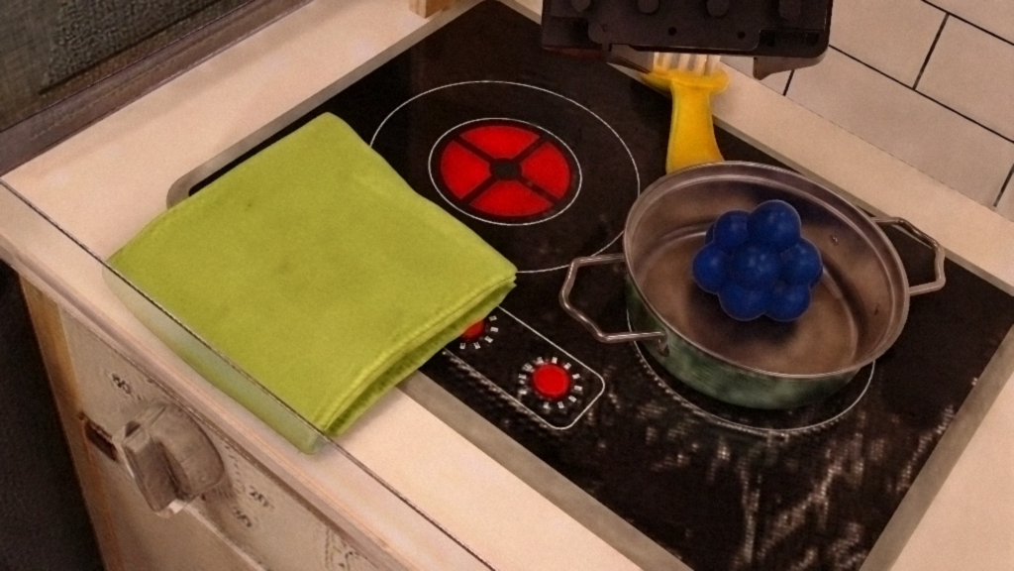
Input: Determine whether the oven knob is wider than 0.015 m. Answer in JSON.
Output: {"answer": true}
Input: will need to grip the blue berries, how wide is it
Give it in m. Answer in JSON.
Output: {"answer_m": 0.04}
Input: How long would a straight line from the blue berries at (769, 242) to the oven knob at (166, 443) be in m? Answer in JSON.
Output: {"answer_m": 0.22}
Input: Need depth of the blue berries from the camera. Give it in m. Answer in JSON.
Output: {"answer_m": 0.40}
